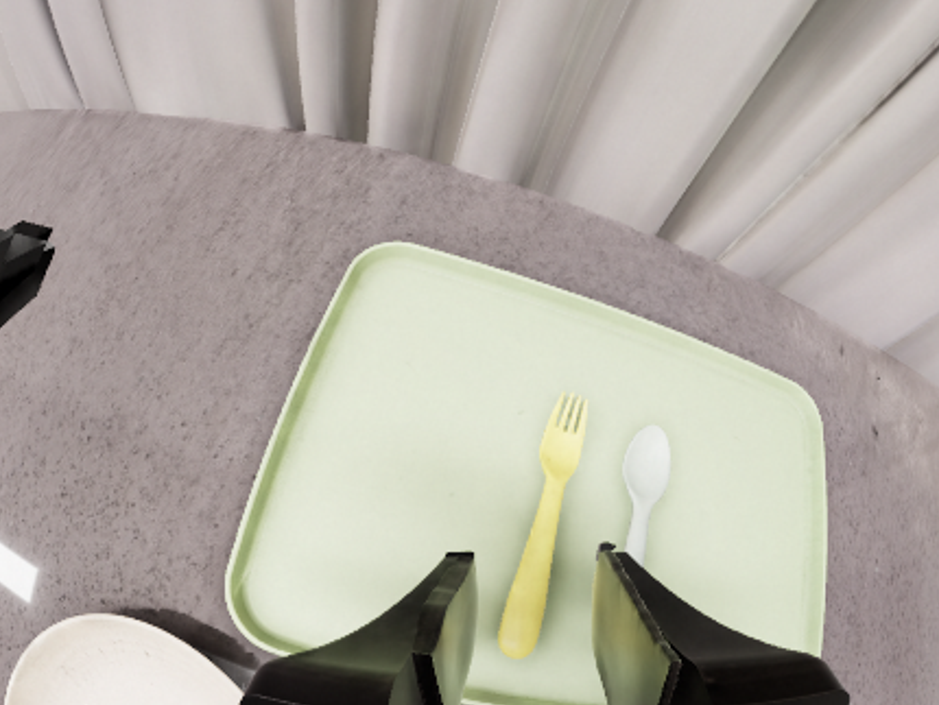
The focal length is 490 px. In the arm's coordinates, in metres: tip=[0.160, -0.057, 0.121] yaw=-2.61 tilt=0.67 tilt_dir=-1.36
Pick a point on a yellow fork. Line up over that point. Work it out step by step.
Yellow fork: pixel (529, 603)
Going straight down, the gripper lands at: (465, 603)
Gap right in the picture: about 0.033 m
Gap up in the picture: about 0.000 m
Picture right, in the arm's axes = (cos(yaw), sin(yaw)) = (cos(-2.61), sin(-2.61)) = (-0.862, -0.507)
Picture up, in the arm's axes = (-sin(yaw), cos(yaw)) = (0.507, -0.862)
Move = gap right * picture right + gap up * picture up = 0.033 * (-0.862, -0.507) + 0.000 * (0.507, -0.862) = (-0.028, -0.017) m
Goal = tip + move = (0.160, -0.057) + (-0.028, -0.017) = (0.132, -0.074) m
Distance to move = sqrt((-0.028)^2 + (-0.017)^2) = 0.033 m
Lined up already (within 0.02 m)? 0.033 >= 0.02, so no
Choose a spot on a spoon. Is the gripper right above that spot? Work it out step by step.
Spoon: pixel (640, 452)
Going straight down, the gripper lands at: (465, 603)
Gap right in the picture: about 0.106 m
Gap up in the picture: about 0.093 m
Picture right, in the arm's axes = (cos(yaw), sin(yaw)) = (cos(-2.61), sin(-2.61)) = (-0.862, -0.507)
Picture up, in the arm's axes = (-sin(yaw), cos(yaw)) = (0.507, -0.862)
Move = gap right * picture right + gap up * picture up = 0.106 * (-0.862, -0.507) + 0.093 * (0.507, -0.862) = (-0.044, -0.134) m
Goal = tip + move = (0.160, -0.057) + (-0.044, -0.134) = (0.116, -0.191) m
Distance to move = sqrt((-0.044)^2 + (-0.134)^2) = 0.141 m
Lined up (within 0.02 m)? 0.141 >= 0.02, so no
